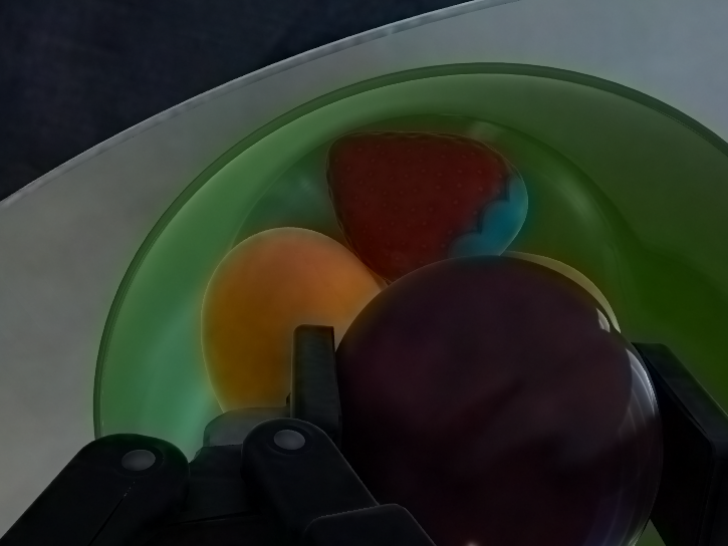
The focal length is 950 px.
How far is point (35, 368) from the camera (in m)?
0.290
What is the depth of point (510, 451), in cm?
12.9
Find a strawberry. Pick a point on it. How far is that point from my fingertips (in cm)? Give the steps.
Where the fingertips would meet: at (466, 380), depth ≈ 17.1 cm
Strawberry: at (450, 187), depth ≈ 22.5 cm
Ahead = object depth − fingertip depth = 22.5 − 17.1 = 5.4 cm
Right of the fingertips ≈ 0.7 cm
Down from the fingertips ≈ -3.6 cm
Distance = √(ahead² + right² + down²) = √(5.4² + 0.7² + (-3.6)²) = 6.5 cm
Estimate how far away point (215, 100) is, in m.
0.265
